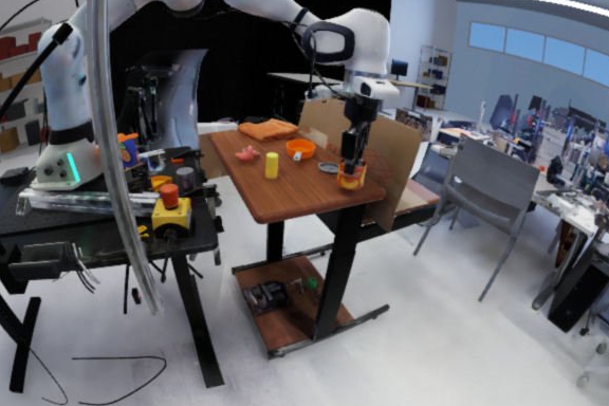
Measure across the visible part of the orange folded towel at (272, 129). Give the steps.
Actual size ≈ 19.4 cm
Opposite edges: (245, 134), (296, 126)
Apparent size = √((296 − 245)² + (134 − 126)²) = 52 px
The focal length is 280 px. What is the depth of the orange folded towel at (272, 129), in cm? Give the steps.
Depth = focal length × actual size / apparent size = 280 × 19.4 / 52 = 104.5 cm
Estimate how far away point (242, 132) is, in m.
1.009
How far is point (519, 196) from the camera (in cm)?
97.8
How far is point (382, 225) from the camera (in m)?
0.743
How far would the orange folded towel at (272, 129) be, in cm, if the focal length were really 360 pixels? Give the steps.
Depth = focal length × actual size / apparent size = 360 × 19.4 / 52 = 134.3 cm
